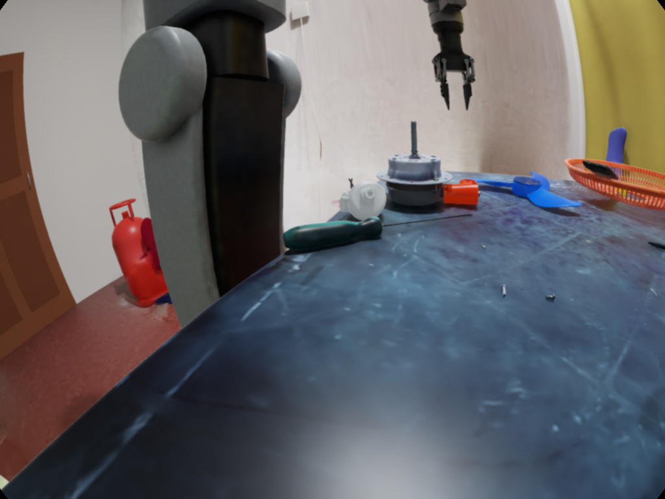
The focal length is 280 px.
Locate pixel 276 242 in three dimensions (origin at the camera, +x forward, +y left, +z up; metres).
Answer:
(0.489, 0.099, 0.013)

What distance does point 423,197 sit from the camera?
32.0cm

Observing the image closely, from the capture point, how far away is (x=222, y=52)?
0.874 ft

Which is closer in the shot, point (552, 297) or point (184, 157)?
point (552, 297)

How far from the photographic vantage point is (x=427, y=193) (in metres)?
0.318

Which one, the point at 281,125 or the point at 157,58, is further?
the point at 281,125

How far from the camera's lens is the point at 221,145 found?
0.992ft

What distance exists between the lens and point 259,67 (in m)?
0.322

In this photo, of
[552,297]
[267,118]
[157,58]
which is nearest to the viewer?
[552,297]

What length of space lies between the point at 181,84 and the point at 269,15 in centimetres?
18.7

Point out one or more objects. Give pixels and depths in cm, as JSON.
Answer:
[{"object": "white gearbox", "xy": [363, 201], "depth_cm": 27.8}, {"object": "grey fan motor", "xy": [419, 186], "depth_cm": 31.3}, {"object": "orange fan grille", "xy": [609, 191], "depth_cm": 28.2}]

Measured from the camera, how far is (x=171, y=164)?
0.294m

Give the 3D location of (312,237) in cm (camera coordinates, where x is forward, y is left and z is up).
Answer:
(22.7, 1.6, 1.0)

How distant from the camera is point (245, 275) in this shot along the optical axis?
1.384ft

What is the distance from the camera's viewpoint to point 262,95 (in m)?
0.338

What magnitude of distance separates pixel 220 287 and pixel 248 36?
356 mm

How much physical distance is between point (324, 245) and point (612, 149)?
0.987 m

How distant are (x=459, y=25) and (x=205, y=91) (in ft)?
1.723
